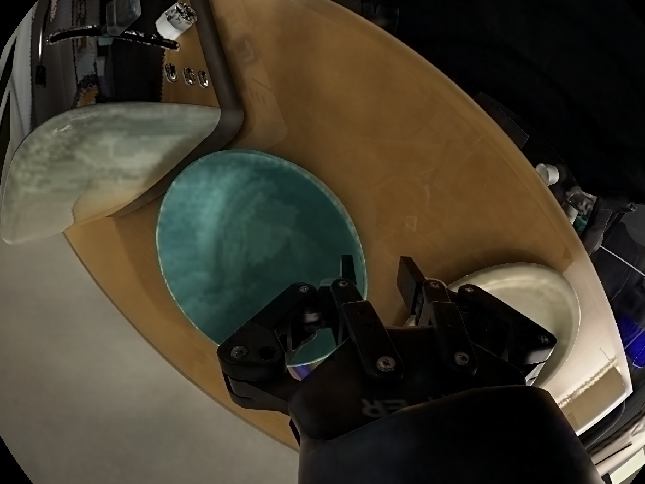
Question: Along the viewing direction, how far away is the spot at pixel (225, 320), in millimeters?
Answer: Roughly 229 mm

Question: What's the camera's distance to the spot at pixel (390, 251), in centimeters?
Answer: Roughly 22.0 cm

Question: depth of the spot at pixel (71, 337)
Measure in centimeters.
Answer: Roughly 28.9 cm

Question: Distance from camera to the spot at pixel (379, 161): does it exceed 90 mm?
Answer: Yes

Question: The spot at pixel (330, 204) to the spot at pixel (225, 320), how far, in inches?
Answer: Roughly 5.7 in

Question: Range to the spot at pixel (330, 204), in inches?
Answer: Roughly 7.9 in

